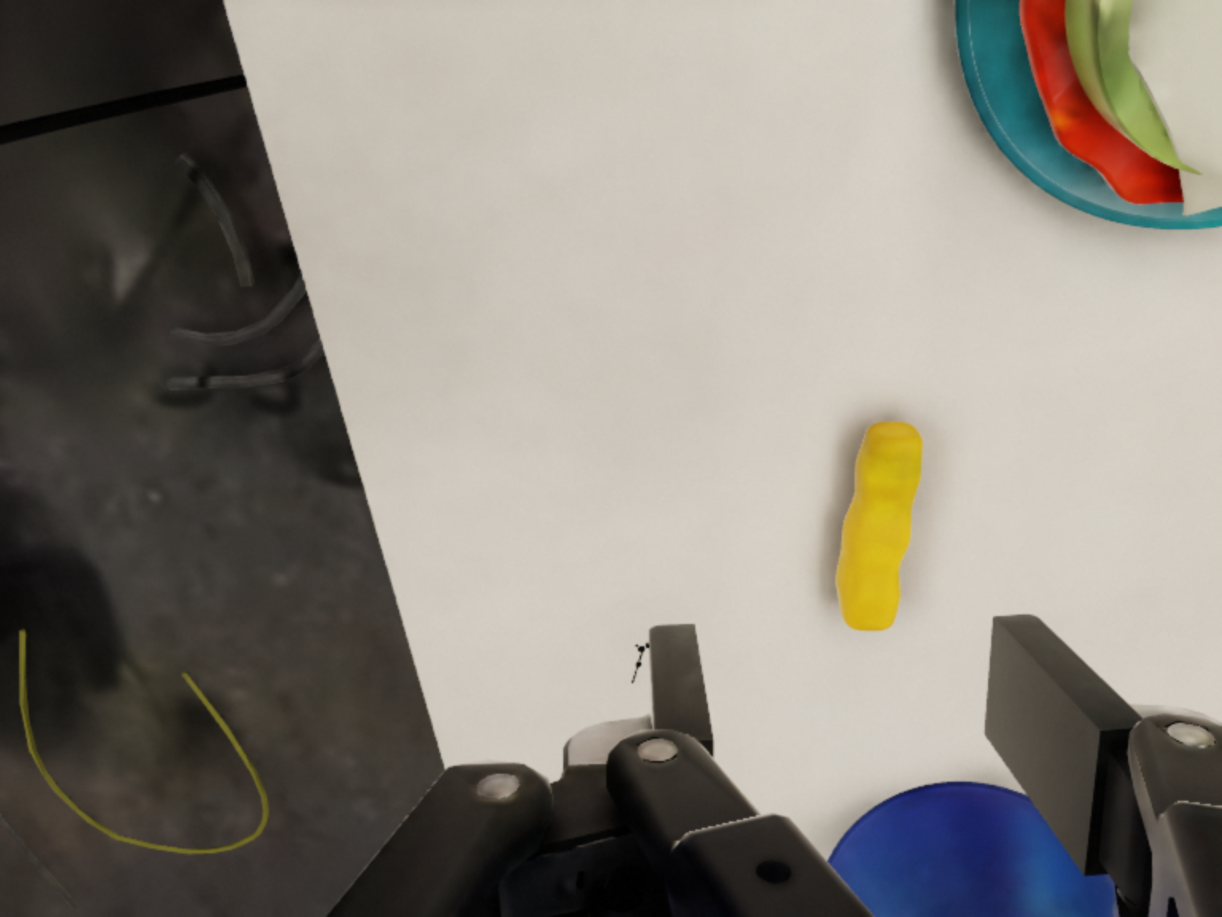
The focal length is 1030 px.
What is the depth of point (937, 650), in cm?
26.7
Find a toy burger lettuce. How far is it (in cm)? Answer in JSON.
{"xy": [1108, 67], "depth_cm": 16.1}
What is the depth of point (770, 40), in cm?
19.1
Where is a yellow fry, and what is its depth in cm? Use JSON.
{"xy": [893, 462], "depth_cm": 22.3}
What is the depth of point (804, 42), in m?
0.191
